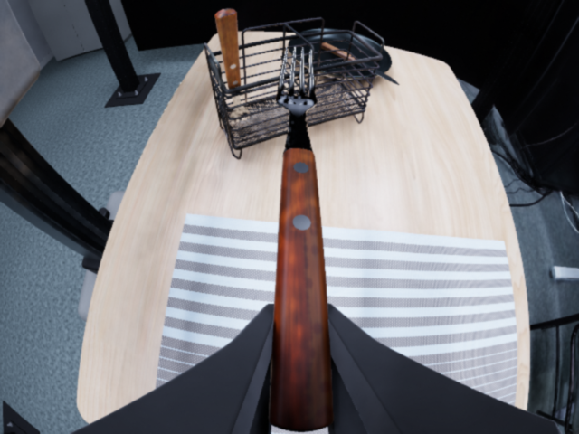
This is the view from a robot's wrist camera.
Depth ordering question: the black wire utensil basket @ [224, 108] in front of the fork @ [298, 321] relative to the camera? no
Less than 30 centimeters between the lens and the folding chair @ [562, 322]? no
The fork @ [298, 321] to the folding chair @ [562, 322], how far? Measure in cm. Round it. 99
